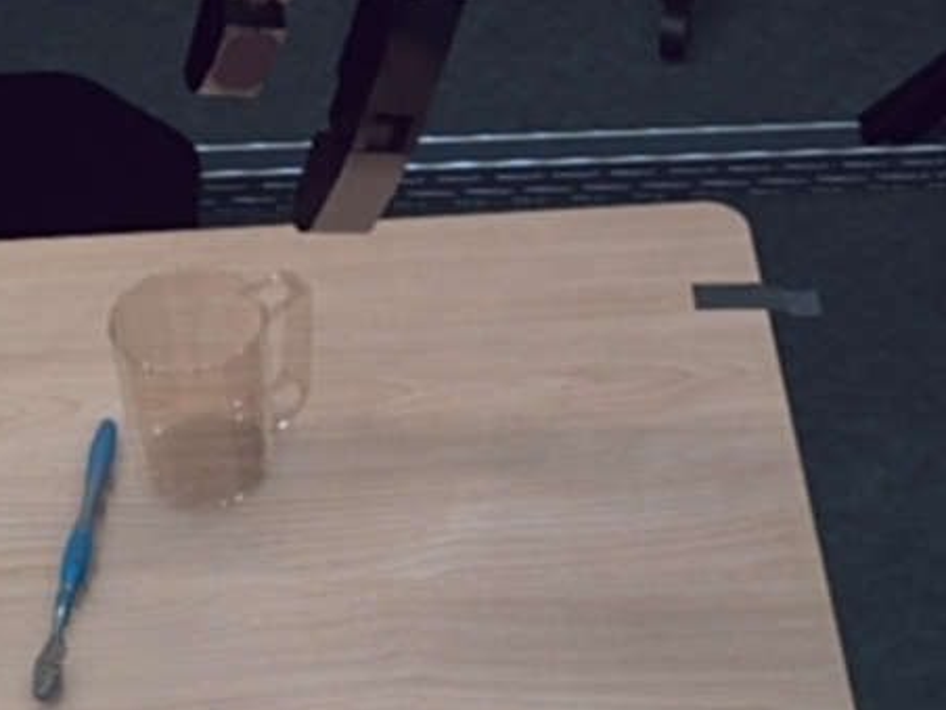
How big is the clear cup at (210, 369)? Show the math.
Physical size ≈ 12.2 cm
Edges: (210, 265), (210, 511)
Size in pixels = 511 − 265 = 246 px
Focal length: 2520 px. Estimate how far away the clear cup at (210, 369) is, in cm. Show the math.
Distance from the camera = focal length × physical size ÷ size in pixels = 2520 × 12.2 ÷ 246 = 125.0 cm
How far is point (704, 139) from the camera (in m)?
2.391
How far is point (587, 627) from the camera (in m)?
1.187
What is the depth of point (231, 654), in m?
1.189
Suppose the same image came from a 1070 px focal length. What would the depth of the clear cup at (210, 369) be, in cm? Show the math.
Distance from the camera = focal length × physical size ÷ size in pixels = 1070 × 12.2 ÷ 246 = 53.1 cm
